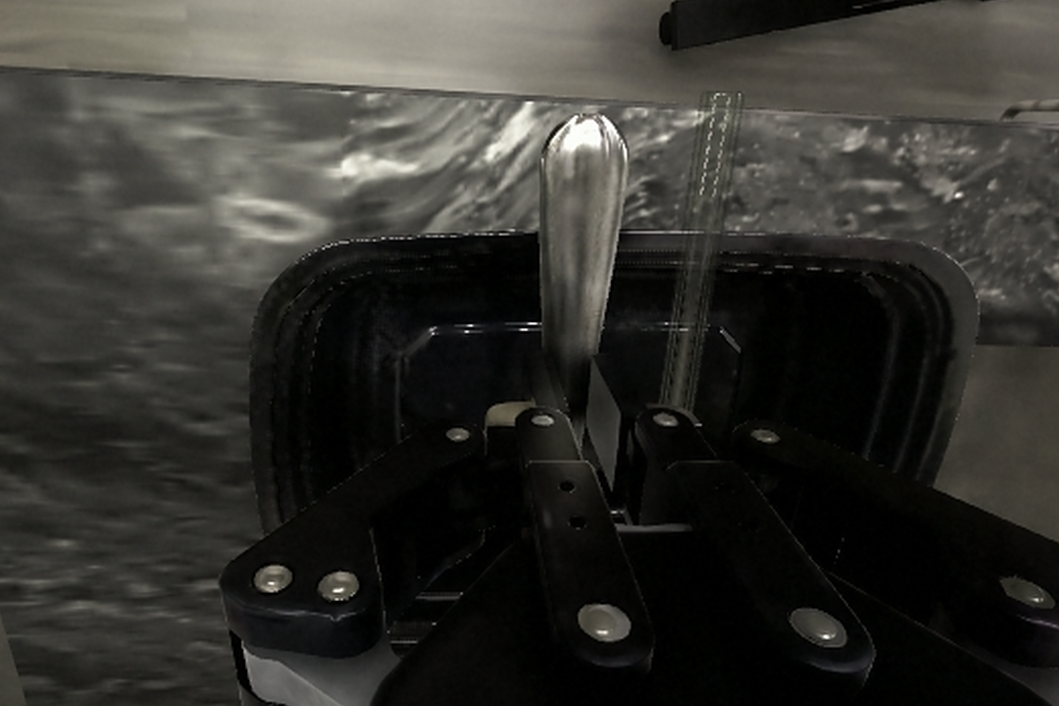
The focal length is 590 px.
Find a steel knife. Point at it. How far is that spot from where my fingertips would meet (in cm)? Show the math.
Where the fingertips would meet: pixel (567, 385), depth ≈ 17.2 cm
Steel knife: pixel (583, 149), depth ≈ 14.3 cm
Forward = object depth - fingertip depth = 14.3 - 17.2 = -2.9 cm
Right of the fingertips ≈ -0.1 cm
Down from the fingertips ≈ -5.9 cm
Distance = √(forward² + right² + down²) = √((-2.9)² + (-0.1)² + (-5.9)²) = 6.6 cm
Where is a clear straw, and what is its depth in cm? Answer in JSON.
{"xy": [684, 378], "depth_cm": 17.3}
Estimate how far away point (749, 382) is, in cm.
24.4
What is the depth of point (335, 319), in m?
0.209
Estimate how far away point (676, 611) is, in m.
0.081
